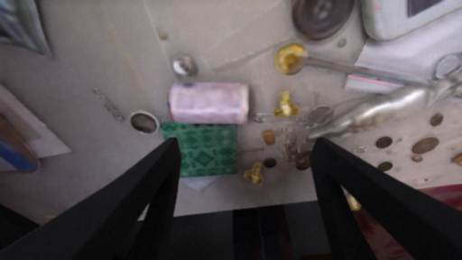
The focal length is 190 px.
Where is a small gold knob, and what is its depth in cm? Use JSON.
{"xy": [291, 53], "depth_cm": 11.4}
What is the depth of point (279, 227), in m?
0.515
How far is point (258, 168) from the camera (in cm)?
17.8
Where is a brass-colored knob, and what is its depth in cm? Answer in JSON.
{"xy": [256, 179], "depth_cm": 17.4}
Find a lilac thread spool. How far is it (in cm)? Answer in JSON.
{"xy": [196, 110], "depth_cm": 11.4}
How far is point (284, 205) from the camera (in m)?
1.583
